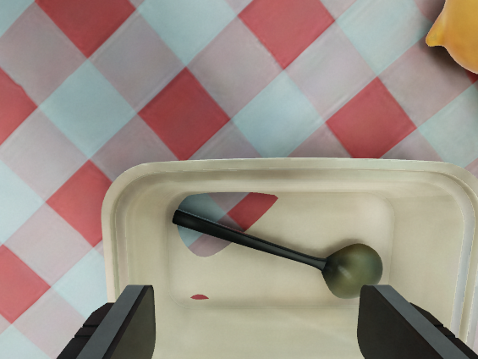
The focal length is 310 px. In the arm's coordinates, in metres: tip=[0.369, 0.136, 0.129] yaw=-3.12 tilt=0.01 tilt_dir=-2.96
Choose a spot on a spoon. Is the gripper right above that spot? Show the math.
Spoon: pixel (356, 262)
Going straight down, the gripper lands at: (241, 221)
Offset right in the picture ≈ 0.068 m
Offset up in the picture ≈ -0.021 m
Picture right, in the arm's axes = (cos(yaw), sin(yaw)) = (cos(-3.12), sin(-3.12)) = (-1.000, -0.022)
Picture up, in the arm's axes = (-sin(yaw), cos(yaw)) = (0.022, -1.000)
Move = offset right × picture right + offset up × picture up = 0.068 × (-1.000, -0.022) + (-0.021) × (0.022, -1.000) = (-0.068, 0.020) m
Goal = tip + move = (0.369, 0.136) + (-0.068, 0.020) = (0.301, 0.156) m
Distance to move = √((-0.068)² + 0.020²) = 0.071 m
Lined up (within 0.02 m)? 0.071 ≥ 0.02, so no
